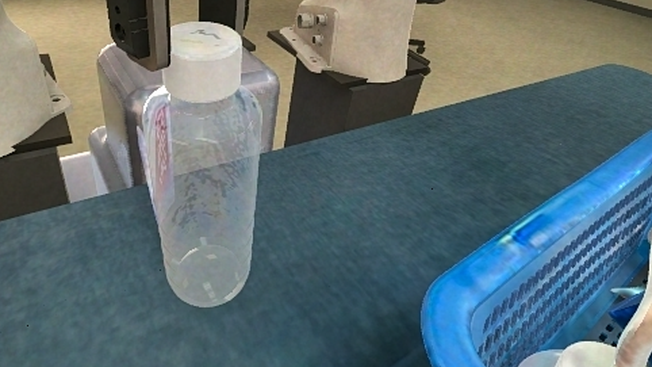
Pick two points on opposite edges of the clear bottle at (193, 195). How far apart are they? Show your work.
Real span ≈ 5.4 cm
Edges: (150, 195), (255, 195)
Apparent span = 255 − 150 = 105 px
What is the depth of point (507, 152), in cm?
44.7
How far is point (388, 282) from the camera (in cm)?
28.7
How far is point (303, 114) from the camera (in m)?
0.659
